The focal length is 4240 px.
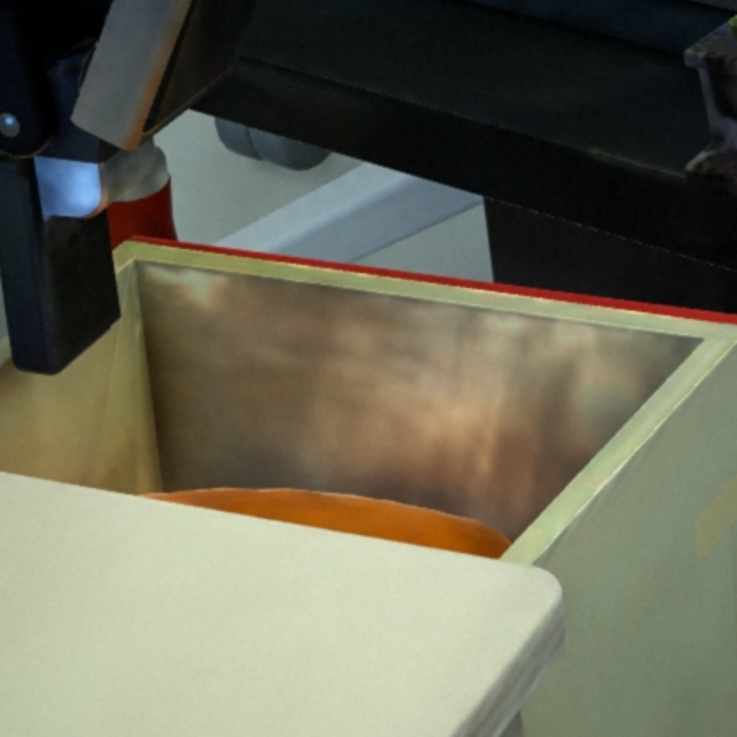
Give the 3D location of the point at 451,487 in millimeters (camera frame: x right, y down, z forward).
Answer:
(14, 20, 698)

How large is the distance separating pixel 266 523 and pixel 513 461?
10.4 cm

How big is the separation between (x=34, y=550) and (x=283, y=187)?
1811 mm

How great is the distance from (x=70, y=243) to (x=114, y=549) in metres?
0.076

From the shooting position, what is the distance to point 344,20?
2.883 feet

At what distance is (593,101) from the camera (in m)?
0.833

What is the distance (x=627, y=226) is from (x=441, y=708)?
281 millimetres

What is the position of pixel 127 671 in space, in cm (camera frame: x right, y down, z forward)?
(-3.2, 4.0, 56.6)

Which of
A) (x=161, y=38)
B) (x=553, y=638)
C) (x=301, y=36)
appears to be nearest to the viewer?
(x=553, y=638)

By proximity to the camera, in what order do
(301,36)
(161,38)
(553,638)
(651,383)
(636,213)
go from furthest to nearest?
(301,36) → (636,213) → (651,383) → (161,38) → (553,638)

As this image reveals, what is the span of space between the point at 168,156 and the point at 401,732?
75.53 inches

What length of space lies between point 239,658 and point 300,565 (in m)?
0.022

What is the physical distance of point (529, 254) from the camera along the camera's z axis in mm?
973

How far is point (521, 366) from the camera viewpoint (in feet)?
2.233

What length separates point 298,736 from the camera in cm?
54.8

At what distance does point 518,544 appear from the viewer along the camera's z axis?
23.88 inches

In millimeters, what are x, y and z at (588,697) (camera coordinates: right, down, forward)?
(32, 49, 626)

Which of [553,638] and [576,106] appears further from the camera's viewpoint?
[576,106]

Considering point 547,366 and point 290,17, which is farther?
point 290,17

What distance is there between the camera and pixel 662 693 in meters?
0.652

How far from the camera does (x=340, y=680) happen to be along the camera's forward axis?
1.831 feet

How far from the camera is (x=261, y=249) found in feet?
6.835
